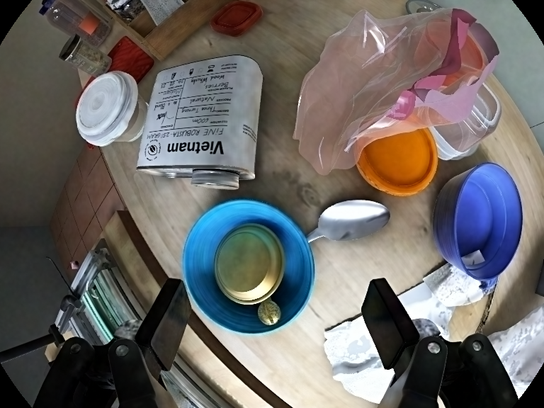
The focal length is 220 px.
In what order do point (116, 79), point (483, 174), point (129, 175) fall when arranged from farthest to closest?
1. point (129, 175)
2. point (116, 79)
3. point (483, 174)

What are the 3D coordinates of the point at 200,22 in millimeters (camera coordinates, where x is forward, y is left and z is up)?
(229, 105, 268)

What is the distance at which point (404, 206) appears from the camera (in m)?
0.186

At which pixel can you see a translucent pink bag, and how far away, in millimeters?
(387, 69), 155 millimeters

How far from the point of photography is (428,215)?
18.0 centimetres

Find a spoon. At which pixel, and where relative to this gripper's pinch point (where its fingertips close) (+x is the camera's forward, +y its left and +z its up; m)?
[351,220], offset (0.087, -0.071, 0.023)

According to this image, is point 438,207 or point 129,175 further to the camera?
point 129,175

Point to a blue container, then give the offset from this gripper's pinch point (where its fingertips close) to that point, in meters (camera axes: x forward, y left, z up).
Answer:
(479, 192), offset (0.060, -0.228, 0.051)

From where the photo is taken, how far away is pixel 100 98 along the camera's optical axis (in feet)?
0.569

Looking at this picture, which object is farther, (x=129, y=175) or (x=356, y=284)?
(x=129, y=175)

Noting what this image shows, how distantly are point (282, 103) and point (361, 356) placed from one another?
289 millimetres

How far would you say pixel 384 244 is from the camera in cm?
18.8

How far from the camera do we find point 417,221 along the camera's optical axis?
0.182 meters

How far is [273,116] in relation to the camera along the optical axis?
0.212 m

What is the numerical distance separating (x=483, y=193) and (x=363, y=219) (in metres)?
0.159

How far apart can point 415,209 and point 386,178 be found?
0.061 m

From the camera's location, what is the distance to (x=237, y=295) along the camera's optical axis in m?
0.177

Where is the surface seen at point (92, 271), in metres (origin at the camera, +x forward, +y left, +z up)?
(0.264, 0.301, -0.113)

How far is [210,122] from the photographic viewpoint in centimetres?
15.9

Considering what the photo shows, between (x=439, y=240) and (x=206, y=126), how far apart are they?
0.759ft

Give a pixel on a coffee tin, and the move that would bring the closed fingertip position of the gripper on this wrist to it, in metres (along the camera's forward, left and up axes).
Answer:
(205, 106), offset (0.058, 0.058, 0.118)
